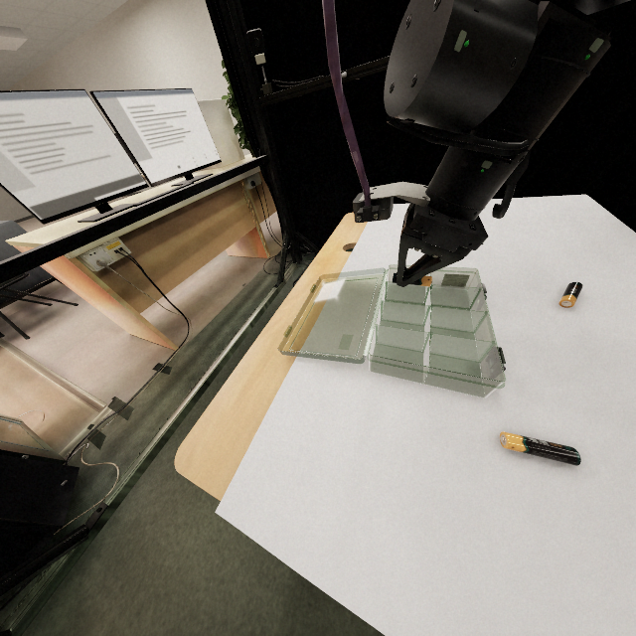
Question: Can you tell if the spot at pixel [220, 229] is closer to the camera than the spot at pixel [128, 265]? Yes or no?
Answer: No

Question: Check which of the spot at pixel [497, 276] and the spot at pixel [234, 412] is farther from the camera.
Answer: The spot at pixel [497, 276]

Question: What's the camera depth reading for the spot at pixel [276, 593]? A rough figure will do. Say it as you would aloud.
Answer: Fifty-eight centimetres

Question: In terms of distance from the camera, by what margin does the spot at pixel [625, 102] exceed the spot at pixel [315, 383]? A rough figure will do. Say it as you would aloud.
Answer: Fifty-five centimetres

